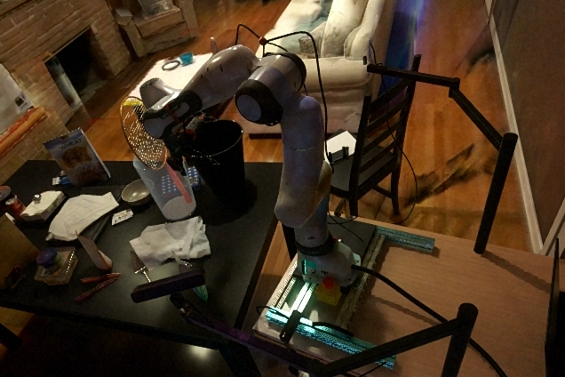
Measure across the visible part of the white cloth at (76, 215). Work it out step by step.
True size: about 33.6 cm
Opposite edges: (46, 240), (103, 194)
Size in the image = sqrt((103 - 46)^2 + (240 - 194)^2) = 73 px
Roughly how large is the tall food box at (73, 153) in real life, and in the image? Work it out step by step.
True size: about 30.9 cm
Opposite edges: (61, 135), (93, 184)
Size in the image = sqrt((93 - 61)^2 + (184 - 135)^2) = 59 px
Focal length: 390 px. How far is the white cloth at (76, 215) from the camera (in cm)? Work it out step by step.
Depth = focal length * true size / size in the image = 390 * 33.6 / 73 = 179.5 cm
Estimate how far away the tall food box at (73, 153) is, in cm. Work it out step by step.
Depth = focal length * true size / size in the image = 390 * 30.9 / 59 = 204.3 cm
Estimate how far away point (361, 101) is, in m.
2.913
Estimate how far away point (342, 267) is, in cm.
128.1
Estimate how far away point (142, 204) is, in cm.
190.1
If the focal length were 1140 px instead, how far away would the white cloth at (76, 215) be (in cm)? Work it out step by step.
Depth = focal length * true size / size in the image = 1140 * 33.6 / 73 = 524.7 cm
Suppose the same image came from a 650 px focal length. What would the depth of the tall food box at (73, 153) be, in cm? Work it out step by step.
Depth = focal length * true size / size in the image = 650 * 30.9 / 59 = 340.4 cm
